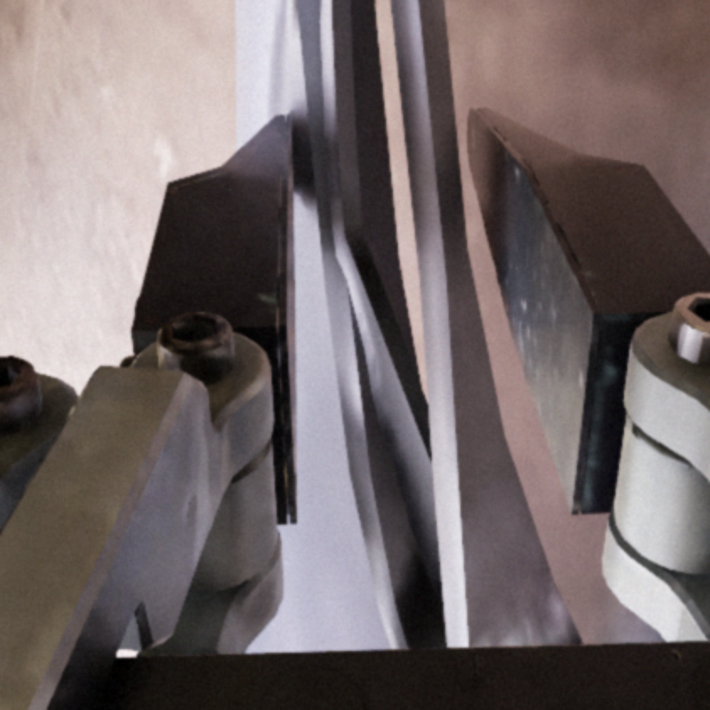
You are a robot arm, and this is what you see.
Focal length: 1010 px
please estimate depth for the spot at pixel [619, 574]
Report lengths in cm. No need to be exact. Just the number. 8
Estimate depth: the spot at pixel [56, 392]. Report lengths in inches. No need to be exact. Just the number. 3
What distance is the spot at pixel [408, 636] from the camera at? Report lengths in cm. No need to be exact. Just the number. 13
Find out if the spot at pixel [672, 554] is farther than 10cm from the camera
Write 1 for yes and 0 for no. 0
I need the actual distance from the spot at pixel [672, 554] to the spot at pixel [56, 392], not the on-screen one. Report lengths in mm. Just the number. 45
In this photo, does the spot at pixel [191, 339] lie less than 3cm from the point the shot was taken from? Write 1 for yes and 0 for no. 0
